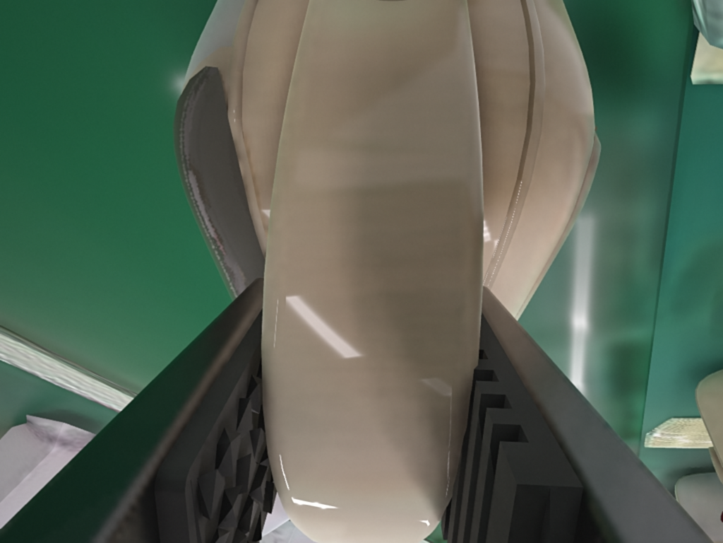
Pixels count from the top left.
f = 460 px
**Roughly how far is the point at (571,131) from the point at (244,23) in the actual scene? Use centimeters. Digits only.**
4.7

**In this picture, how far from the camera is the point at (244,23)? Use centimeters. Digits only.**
6.3

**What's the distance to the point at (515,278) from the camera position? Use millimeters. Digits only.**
83

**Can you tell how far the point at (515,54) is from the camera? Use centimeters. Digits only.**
6.0

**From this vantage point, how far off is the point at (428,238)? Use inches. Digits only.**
1.6

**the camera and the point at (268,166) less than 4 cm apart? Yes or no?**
no

